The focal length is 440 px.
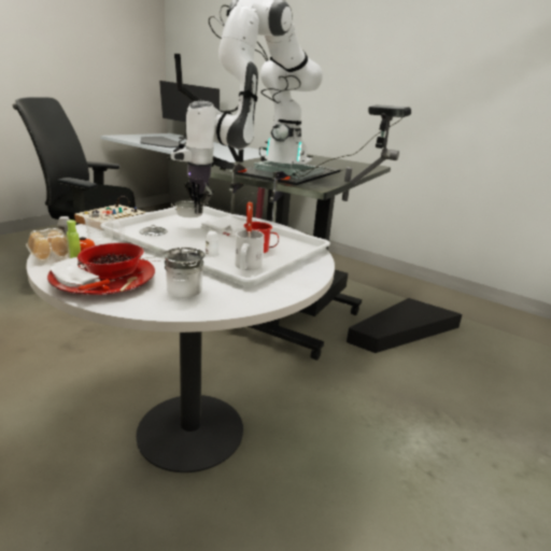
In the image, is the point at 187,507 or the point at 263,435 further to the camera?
the point at 263,435

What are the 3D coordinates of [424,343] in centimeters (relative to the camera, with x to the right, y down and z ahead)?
(81.3, 37.3, 239.7)

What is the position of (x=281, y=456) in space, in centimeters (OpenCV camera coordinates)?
(2.1, 65.7, 159.2)

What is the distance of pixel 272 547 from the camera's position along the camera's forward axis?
1278 millimetres

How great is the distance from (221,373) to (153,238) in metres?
0.824

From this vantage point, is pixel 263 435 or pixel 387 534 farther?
pixel 263 435

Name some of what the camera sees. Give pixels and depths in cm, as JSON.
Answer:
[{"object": "red bowl", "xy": [119, 270], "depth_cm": 110.7}, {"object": "small steel pot", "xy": [189, 212], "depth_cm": 147.8}]

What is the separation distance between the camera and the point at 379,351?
2.280 metres

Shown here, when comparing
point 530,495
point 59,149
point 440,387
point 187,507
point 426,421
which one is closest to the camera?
point 187,507

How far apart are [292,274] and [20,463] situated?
1127 mm

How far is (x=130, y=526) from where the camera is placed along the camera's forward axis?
130.3 centimetres

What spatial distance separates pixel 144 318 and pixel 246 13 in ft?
3.216

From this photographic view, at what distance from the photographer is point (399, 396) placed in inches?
77.21

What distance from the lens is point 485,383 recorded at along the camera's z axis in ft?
6.890

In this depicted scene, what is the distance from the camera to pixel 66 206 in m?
2.690

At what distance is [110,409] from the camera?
1.749 m

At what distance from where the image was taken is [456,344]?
2412 mm

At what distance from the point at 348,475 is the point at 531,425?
88.0 centimetres
